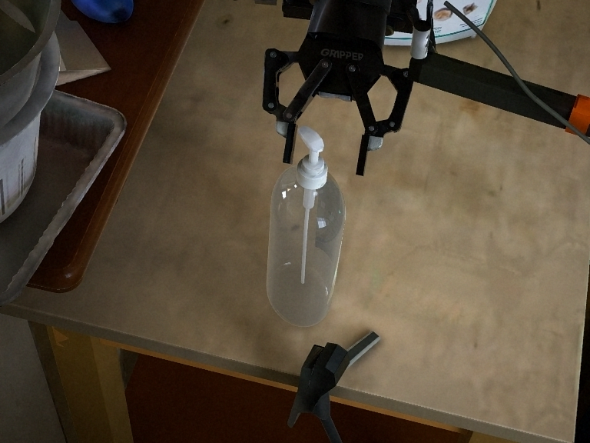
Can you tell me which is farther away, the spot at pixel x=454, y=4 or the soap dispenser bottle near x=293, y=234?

The spot at pixel x=454, y=4.

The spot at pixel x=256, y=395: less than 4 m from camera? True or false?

True.

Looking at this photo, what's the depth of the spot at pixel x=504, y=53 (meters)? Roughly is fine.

Around 1.4 m.

